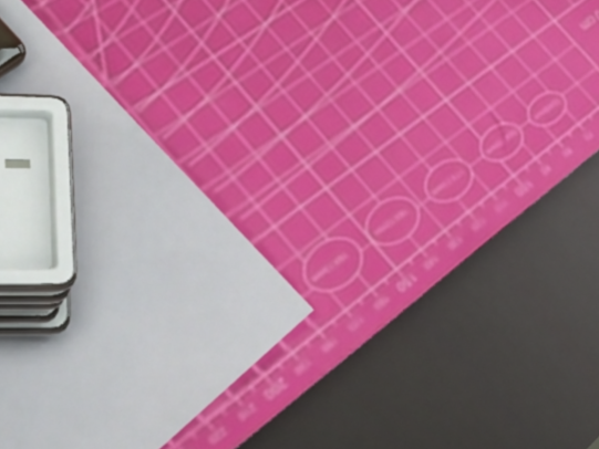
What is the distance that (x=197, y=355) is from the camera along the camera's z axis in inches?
13.78

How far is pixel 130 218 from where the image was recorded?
1.180 ft

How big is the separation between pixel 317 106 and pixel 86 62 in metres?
0.067

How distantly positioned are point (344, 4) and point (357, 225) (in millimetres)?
72

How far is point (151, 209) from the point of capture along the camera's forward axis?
1.188ft

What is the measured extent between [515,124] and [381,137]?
4.4cm

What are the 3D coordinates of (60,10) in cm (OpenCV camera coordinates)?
(-6.7, -6.0, 37.9)

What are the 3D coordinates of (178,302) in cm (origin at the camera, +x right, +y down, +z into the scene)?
(-3.1, 2.0, 35.4)

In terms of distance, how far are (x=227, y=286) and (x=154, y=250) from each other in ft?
0.071

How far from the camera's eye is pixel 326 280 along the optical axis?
0.369 m

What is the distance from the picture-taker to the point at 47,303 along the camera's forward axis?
1.054 ft

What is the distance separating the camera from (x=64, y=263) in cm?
31.6

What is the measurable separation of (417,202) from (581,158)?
57 mm

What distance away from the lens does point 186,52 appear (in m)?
0.385

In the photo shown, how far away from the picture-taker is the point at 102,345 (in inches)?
13.56

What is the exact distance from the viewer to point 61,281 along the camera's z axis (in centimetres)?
31.4

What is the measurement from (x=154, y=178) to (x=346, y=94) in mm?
65

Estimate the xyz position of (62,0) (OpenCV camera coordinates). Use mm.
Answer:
(-67, -63, 381)
